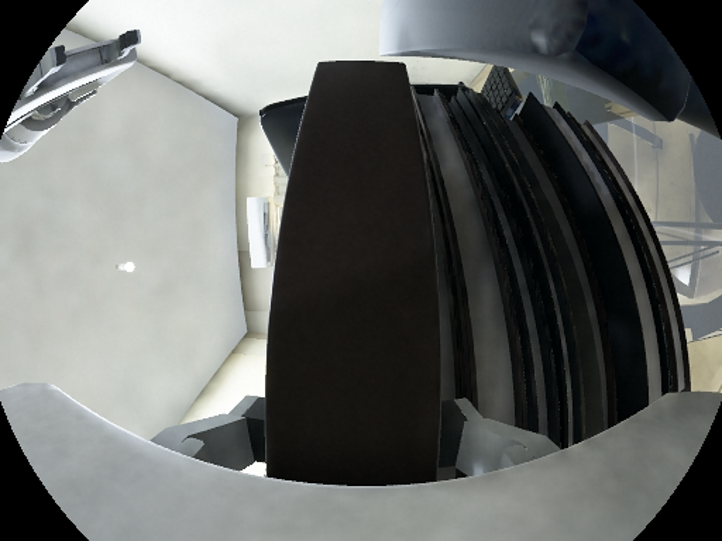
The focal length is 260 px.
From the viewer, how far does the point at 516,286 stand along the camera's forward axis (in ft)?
0.37

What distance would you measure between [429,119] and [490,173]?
0.08m

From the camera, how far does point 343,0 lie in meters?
0.89

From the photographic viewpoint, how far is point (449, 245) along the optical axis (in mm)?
131

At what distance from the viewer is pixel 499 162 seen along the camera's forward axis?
14.8 centimetres

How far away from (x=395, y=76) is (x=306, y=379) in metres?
0.13

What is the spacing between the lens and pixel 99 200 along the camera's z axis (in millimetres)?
1041

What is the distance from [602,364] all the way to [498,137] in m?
0.17

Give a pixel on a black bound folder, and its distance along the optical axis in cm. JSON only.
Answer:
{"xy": [528, 296], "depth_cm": 11.6}

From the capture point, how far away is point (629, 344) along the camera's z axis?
91 millimetres

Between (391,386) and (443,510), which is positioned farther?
(391,386)

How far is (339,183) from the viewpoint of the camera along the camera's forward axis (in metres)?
0.08

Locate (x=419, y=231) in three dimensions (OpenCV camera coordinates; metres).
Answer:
(0.017, -0.011, 0.073)

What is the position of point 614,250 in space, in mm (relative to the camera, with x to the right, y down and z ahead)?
(155, -13, 109)

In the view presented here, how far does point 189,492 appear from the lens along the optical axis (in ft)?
0.08

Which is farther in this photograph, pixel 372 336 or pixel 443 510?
pixel 372 336

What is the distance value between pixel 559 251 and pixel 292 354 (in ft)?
0.49
